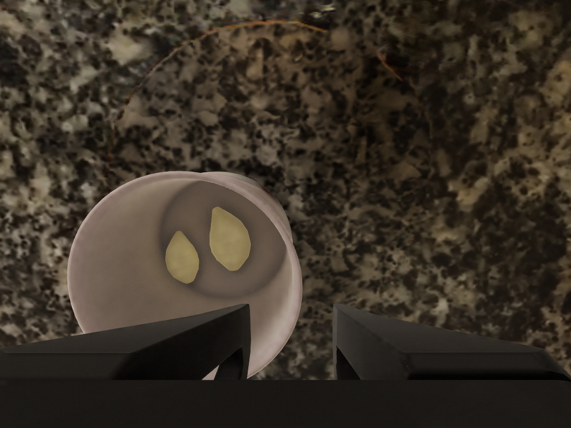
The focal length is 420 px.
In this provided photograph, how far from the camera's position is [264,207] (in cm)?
17.0

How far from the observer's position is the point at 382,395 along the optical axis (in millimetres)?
42

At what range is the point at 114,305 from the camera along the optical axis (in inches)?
8.05

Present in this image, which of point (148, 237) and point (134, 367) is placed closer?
point (134, 367)

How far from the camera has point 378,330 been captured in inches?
2.59

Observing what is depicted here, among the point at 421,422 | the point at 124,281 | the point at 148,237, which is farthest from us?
the point at 148,237

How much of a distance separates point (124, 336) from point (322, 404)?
3.4cm

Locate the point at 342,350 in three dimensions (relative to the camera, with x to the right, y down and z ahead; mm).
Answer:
(13, 31, 95)

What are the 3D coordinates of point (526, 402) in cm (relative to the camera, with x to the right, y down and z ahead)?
(2.3, 1.8, 4.0)

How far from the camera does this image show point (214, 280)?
0.269 meters

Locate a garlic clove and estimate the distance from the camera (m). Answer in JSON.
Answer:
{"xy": [237, 242], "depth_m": 0.241}

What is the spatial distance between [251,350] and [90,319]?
0.236 feet

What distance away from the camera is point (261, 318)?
0.742 feet

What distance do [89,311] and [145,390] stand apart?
0.532 feet

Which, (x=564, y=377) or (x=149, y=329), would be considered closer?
(x=564, y=377)

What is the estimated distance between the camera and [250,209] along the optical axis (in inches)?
10.16

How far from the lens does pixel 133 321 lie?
211mm
